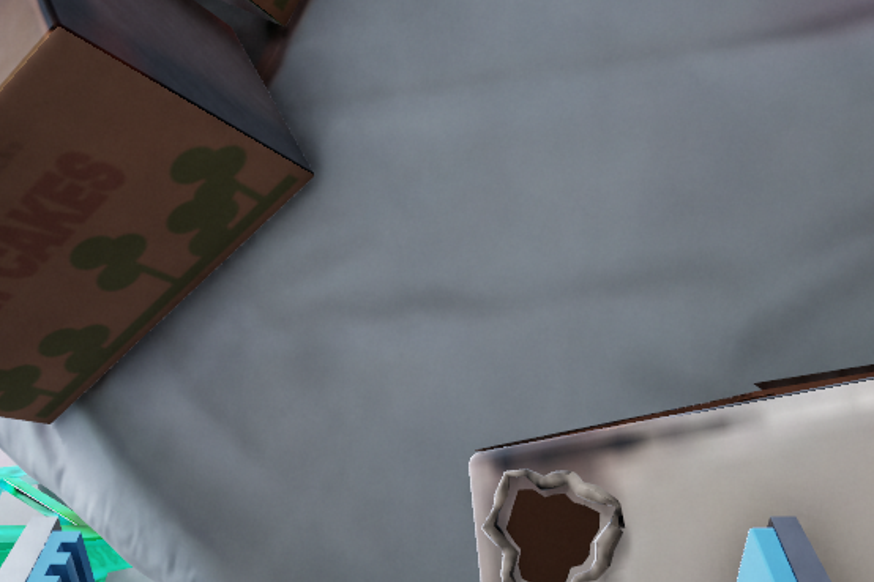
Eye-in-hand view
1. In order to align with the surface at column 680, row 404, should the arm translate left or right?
right
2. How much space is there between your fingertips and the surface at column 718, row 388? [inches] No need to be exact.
10 inches
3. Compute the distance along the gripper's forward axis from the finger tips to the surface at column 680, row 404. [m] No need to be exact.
0.21 meters
